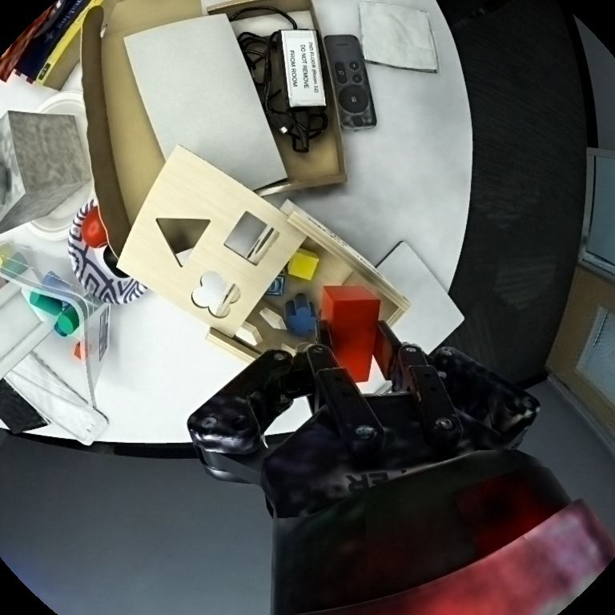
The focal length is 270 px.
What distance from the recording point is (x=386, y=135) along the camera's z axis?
0.295m

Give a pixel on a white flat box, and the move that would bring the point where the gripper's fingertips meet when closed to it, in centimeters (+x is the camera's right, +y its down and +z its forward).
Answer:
(217, 125), offset (-11.8, -20.3, 5.2)

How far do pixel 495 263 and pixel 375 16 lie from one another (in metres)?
1.438

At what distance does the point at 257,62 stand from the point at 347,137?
0.152 metres

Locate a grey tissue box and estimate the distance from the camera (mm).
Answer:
[45,153], 174 mm

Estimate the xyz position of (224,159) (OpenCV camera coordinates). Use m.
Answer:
(-0.084, -0.150, 0.241)

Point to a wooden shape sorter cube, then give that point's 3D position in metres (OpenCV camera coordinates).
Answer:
(237, 308), at (-0.063, 0.001, 0.241)

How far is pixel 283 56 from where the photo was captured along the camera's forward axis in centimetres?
20.0

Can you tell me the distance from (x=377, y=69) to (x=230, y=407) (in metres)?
0.398

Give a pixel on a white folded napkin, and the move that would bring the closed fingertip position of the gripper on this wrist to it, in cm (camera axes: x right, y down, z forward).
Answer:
(391, 34), offset (8.5, -38.0, 4.6)

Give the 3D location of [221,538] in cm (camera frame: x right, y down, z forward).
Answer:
(-48.2, 129.4, 108.9)

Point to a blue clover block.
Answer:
(295, 316)

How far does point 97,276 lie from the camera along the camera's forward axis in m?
0.317

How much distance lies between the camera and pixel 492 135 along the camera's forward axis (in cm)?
94.6

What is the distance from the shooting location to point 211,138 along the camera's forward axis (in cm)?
22.7

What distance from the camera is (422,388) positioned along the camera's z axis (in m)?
0.089

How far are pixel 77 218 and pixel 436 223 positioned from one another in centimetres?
50.3

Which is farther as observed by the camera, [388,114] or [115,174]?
[388,114]

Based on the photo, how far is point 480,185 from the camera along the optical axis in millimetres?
1064

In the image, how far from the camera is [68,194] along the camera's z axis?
0.255 meters

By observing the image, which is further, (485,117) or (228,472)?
(485,117)
